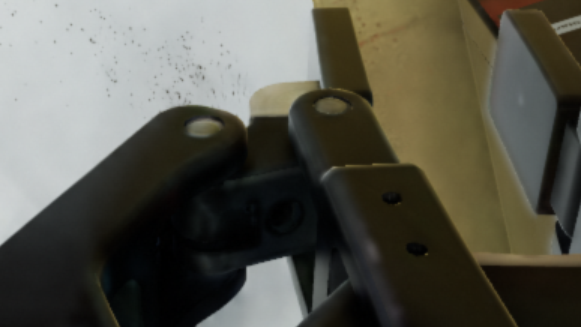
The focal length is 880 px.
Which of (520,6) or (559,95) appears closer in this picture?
(559,95)

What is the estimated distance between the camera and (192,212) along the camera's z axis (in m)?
0.121

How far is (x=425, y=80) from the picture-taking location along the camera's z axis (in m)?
0.525

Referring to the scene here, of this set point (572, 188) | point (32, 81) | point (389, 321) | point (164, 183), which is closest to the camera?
point (389, 321)

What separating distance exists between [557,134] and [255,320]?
1.616ft

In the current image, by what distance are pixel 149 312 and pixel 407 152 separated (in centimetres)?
45.1

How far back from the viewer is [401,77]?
0.522 m

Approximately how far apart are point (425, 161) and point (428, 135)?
0.019 metres

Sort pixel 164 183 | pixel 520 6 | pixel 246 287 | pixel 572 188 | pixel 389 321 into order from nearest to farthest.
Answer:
pixel 389 321
pixel 164 183
pixel 572 188
pixel 520 6
pixel 246 287

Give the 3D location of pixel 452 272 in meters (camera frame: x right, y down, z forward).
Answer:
(0.016, 0.011, 0.089)

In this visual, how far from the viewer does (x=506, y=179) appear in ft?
1.664

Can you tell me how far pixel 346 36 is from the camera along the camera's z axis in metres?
0.153

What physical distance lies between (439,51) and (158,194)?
42.7cm

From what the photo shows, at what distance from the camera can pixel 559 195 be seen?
0.460ft

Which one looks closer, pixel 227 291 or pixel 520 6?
pixel 227 291

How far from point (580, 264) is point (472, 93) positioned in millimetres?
440

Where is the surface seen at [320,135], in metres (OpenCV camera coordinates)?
(0.004, -0.004, 0.118)

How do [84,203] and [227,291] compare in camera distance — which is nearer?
[84,203]

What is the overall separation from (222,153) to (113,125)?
41.4 centimetres

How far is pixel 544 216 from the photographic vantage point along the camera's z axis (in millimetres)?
432

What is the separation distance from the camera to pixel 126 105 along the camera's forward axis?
20.13 inches

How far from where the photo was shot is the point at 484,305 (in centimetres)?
8.5

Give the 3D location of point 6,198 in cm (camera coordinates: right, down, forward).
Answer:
(-17.5, 2.2, 53.8)
